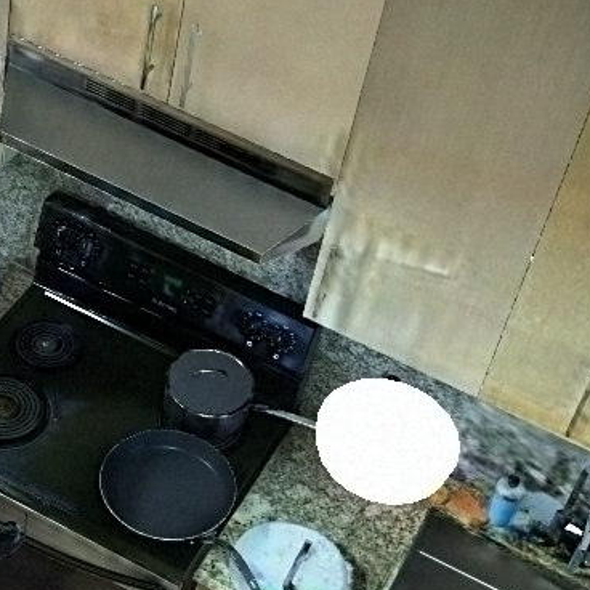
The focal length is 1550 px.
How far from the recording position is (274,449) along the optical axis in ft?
12.796

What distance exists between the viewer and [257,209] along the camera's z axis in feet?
10.322

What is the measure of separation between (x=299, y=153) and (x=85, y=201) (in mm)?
958

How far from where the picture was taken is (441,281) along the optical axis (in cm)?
313.7

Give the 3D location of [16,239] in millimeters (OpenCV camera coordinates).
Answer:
(-734, -146, 4086)

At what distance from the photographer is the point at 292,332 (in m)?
3.727

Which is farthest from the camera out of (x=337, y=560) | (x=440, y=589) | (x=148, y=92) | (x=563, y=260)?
(x=440, y=589)

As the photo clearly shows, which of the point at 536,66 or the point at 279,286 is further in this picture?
the point at 279,286

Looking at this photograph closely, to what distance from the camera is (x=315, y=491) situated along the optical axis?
3.789 metres

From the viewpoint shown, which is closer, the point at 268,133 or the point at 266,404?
the point at 268,133

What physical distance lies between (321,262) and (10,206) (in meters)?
1.119

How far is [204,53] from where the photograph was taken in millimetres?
3042

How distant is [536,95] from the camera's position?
2.775m

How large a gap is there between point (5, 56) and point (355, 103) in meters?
0.817

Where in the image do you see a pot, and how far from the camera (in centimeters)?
(217, 425), 372.3 centimeters

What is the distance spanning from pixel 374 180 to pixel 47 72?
0.750 m

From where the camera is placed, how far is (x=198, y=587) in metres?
3.647

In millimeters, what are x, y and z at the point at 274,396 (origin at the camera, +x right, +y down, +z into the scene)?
(-50, 254, 3885)
